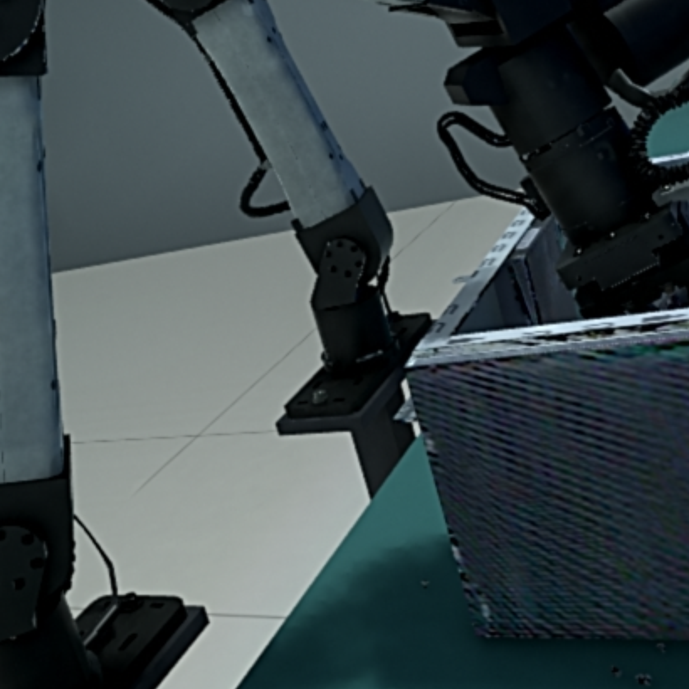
I need to know which is nearer the camera, the spot at (101, 602) or the spot at (308, 157). Answer: The spot at (101, 602)
What distance is the spot at (12, 178) from the camera at? Use centimetres. A rough figure will do. Answer: About 49 cm
Estimate how far from the lens the spot at (261, 116) is. Use centimetres. A rough figure will do. Answer: About 88 cm
What distance is the spot at (683, 237) from the camera at? Use centimetres. A rough figure will do. Answer: About 55 cm
Between the spot at (12, 178) and the spot at (101, 602), what's the distance? Use centimetres. A rough figure will do. Answer: About 30 cm
